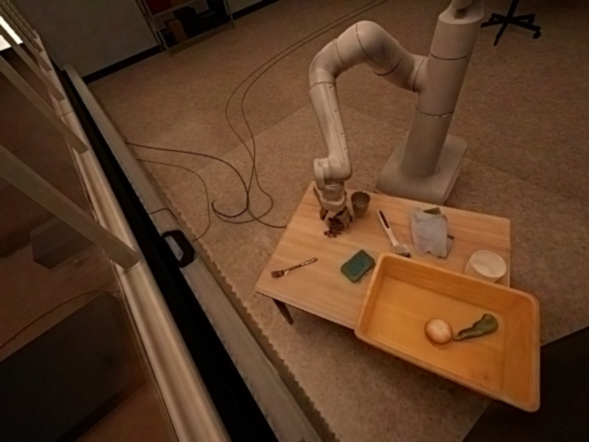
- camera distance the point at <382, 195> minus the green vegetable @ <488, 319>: 398 mm
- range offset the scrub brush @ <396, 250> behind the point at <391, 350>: 273 mm
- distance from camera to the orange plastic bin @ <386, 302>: 869 mm
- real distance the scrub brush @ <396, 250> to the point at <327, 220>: 306 mm
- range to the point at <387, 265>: 869 mm
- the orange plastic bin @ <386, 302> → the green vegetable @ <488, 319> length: 274 mm
